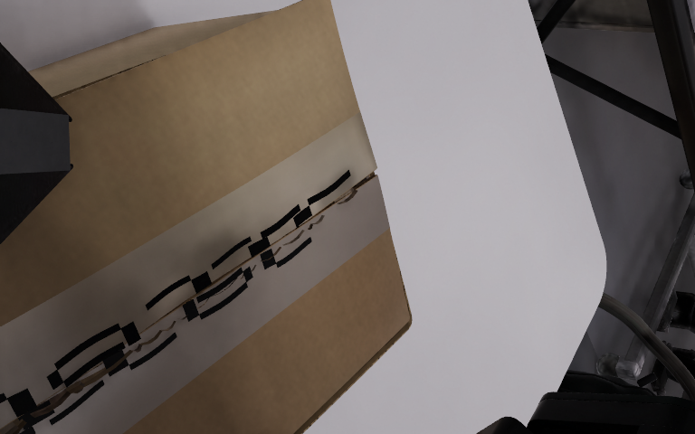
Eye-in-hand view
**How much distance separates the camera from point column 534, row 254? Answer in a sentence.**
Looking through the camera, point column 534, row 254 is about 61.1 cm away.

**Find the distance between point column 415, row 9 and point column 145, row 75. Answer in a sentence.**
The segment joining point column 415, row 9 and point column 145, row 75 has a length of 29.4 cm.

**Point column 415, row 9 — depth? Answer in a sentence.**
Looking through the camera, point column 415, row 9 is about 46.9 cm away.

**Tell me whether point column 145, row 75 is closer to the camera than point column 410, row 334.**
yes

